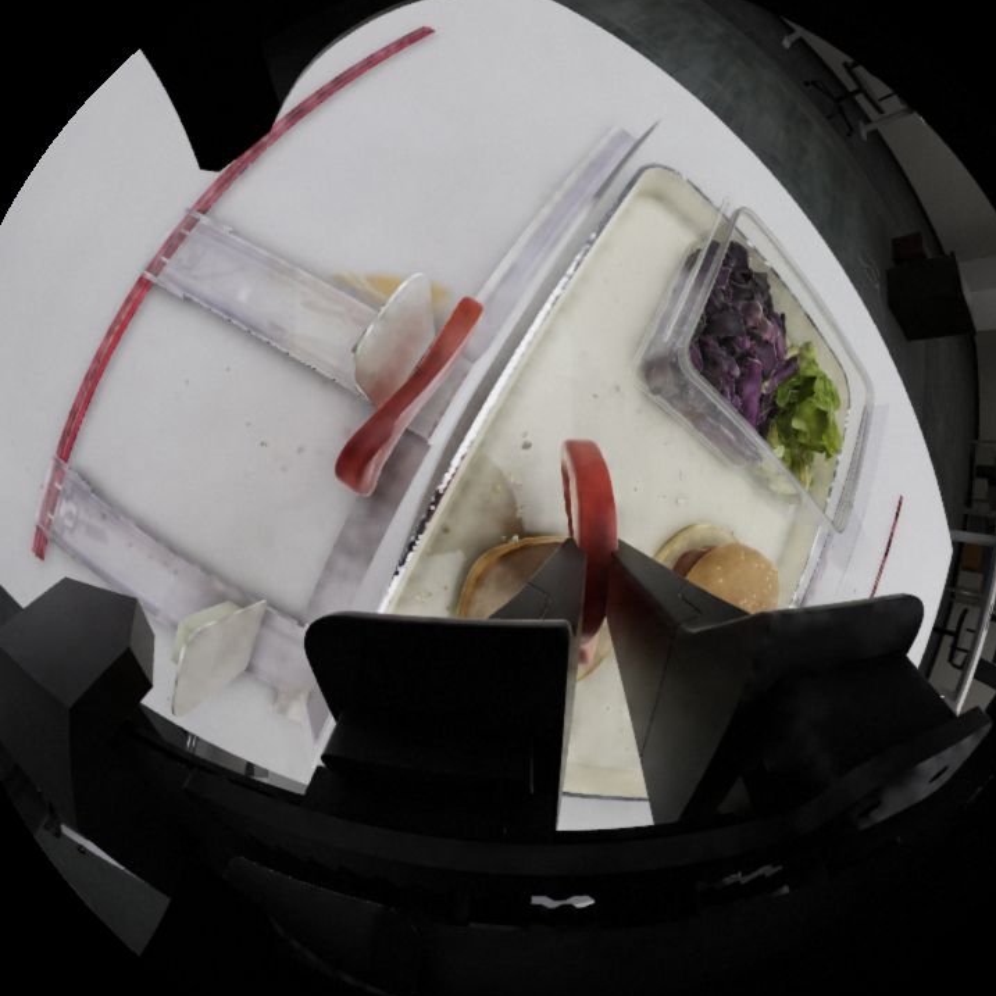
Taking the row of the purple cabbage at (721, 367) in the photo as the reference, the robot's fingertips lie below it.
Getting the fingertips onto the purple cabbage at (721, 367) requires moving 0.083 metres to the right, 0.049 metres up and 0.117 metres forward.
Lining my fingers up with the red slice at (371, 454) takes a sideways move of 0.067 metres to the left.
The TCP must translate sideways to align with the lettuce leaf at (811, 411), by 0.164 metres to the right.
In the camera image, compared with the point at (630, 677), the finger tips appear higher.
